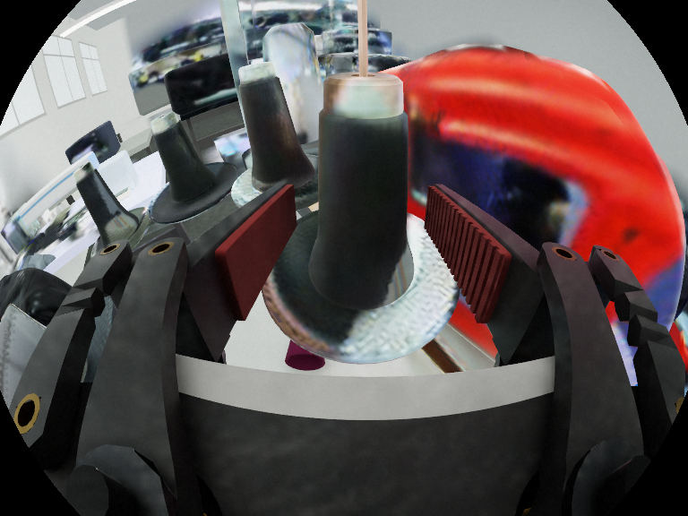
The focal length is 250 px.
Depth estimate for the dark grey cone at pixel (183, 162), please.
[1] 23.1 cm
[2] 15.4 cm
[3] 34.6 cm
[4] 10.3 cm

1

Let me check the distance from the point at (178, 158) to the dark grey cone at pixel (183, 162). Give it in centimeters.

0.8 cm

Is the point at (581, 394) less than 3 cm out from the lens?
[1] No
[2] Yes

2

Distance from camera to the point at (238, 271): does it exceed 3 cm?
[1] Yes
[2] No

1

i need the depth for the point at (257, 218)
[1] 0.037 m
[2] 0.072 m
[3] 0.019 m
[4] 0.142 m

2

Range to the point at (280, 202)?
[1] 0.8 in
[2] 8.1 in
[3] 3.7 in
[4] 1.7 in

3

